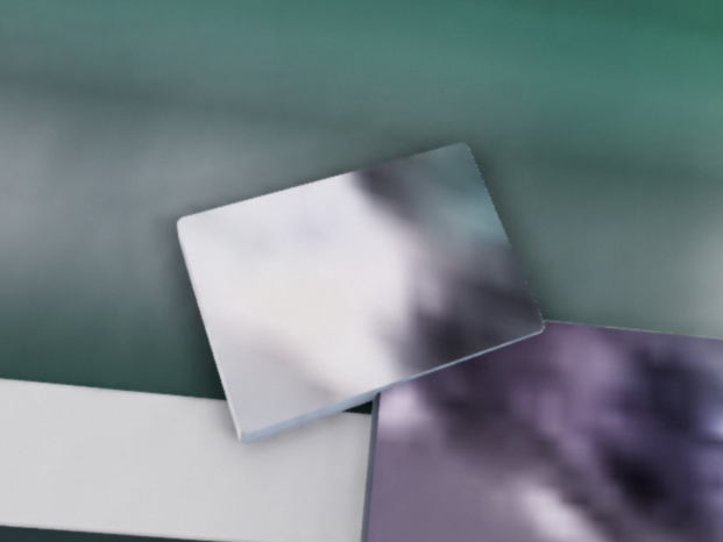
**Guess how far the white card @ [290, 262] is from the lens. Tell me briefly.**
38.0 centimeters from the camera.

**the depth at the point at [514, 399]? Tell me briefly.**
Looks like 37.5 centimeters.

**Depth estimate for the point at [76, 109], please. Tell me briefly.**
Roughly 41.3 centimeters from the viewpoint.

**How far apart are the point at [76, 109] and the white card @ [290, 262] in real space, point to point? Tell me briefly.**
approx 11.1 centimeters

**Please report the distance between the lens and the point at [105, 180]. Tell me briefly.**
About 40.6 centimeters from the camera.

